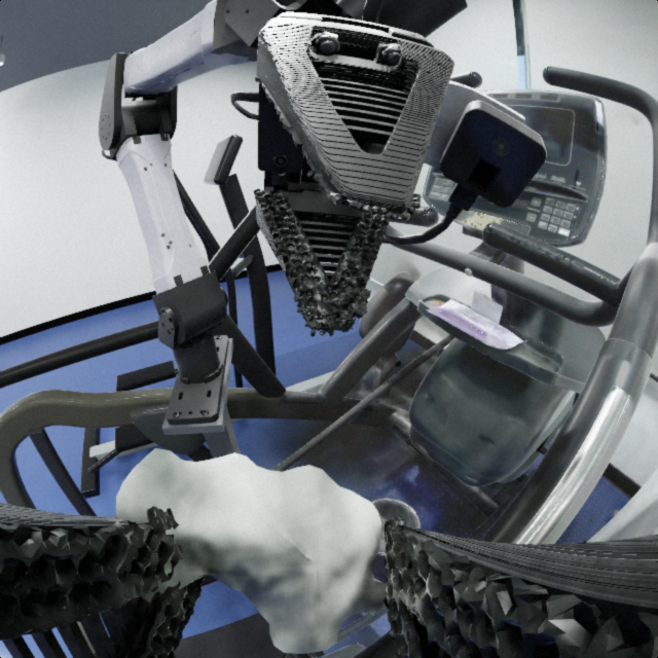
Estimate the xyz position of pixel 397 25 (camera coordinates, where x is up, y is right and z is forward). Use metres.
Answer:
(0.169, 0.038, 0.118)

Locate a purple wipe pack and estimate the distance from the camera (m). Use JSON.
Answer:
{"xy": [472, 323], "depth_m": 0.653}

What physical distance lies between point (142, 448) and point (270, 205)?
6.047 ft

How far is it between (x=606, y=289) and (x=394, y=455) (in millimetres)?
1428

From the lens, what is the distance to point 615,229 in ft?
3.093

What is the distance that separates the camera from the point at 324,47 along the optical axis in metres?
0.072

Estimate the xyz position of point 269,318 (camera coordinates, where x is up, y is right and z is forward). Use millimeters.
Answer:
(58, -319, 1708)

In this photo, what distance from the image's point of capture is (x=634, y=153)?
2.413 feet

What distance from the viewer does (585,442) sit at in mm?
132

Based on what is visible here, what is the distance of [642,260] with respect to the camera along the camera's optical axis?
160 mm

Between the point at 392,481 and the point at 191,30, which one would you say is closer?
the point at 191,30

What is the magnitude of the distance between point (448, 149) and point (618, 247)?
1.482 metres

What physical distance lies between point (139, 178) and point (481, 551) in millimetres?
413

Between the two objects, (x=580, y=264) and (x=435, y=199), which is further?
(x=435, y=199)

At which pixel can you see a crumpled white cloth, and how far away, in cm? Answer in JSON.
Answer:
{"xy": [262, 528], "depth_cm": 4.8}

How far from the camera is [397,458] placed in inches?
60.09

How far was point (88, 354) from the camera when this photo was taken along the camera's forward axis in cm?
56.6

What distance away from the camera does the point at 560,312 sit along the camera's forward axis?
408 mm

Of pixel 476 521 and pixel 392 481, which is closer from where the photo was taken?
pixel 476 521
